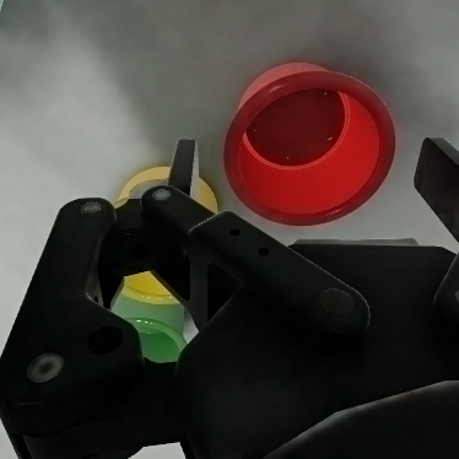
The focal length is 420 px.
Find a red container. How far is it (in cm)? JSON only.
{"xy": [289, 130], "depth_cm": 20.3}
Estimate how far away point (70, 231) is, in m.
0.100
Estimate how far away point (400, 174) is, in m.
0.222
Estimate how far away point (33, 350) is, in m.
0.070
